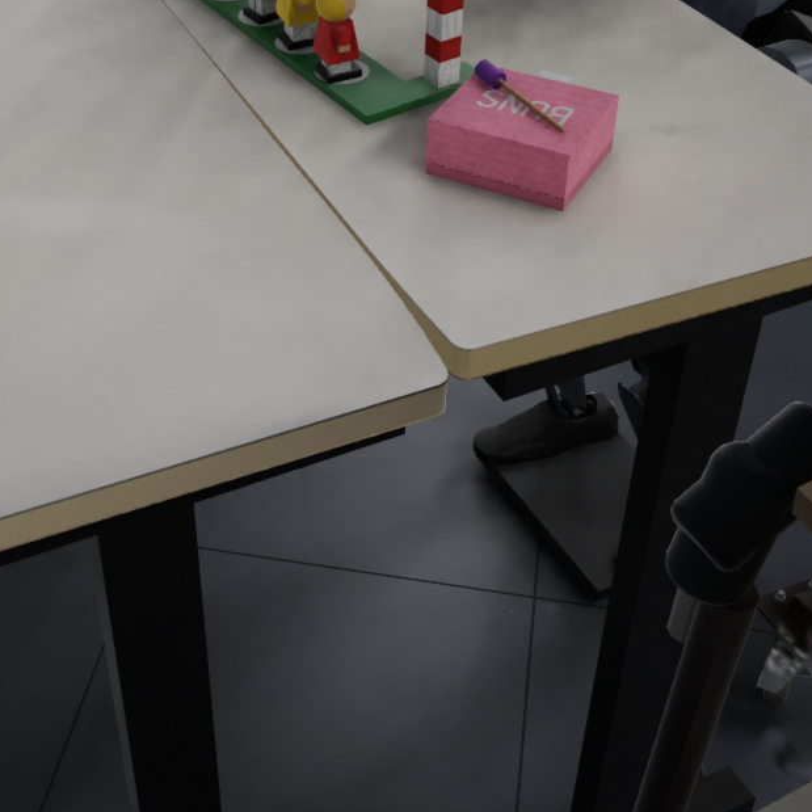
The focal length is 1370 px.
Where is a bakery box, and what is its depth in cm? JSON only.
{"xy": [504, 150], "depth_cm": 93.7}
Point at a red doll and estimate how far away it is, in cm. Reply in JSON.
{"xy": [332, 32], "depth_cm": 105.8}
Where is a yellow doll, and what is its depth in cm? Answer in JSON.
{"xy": [295, 7], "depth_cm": 110.9}
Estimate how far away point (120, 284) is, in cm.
89.9
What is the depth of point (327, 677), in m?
1.615
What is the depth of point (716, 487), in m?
0.341
